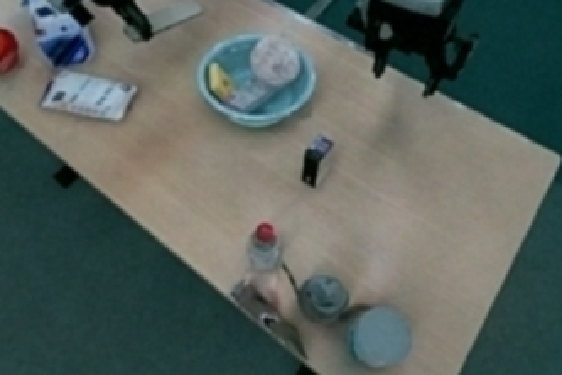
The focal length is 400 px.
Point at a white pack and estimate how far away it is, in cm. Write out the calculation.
Position in the image: (107, 95)
Opposite edges: (45, 87), (129, 101)
Size in pixels = √((129 − 45)² + (101 − 87)²) = 85 px
Actual size ≈ 19.1 cm
Depth = focal length × actual size / size in pixels = 400 × 19.1 / 85 = 89.9 cm
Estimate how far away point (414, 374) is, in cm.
60.9
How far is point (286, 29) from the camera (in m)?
0.978
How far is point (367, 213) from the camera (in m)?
0.738
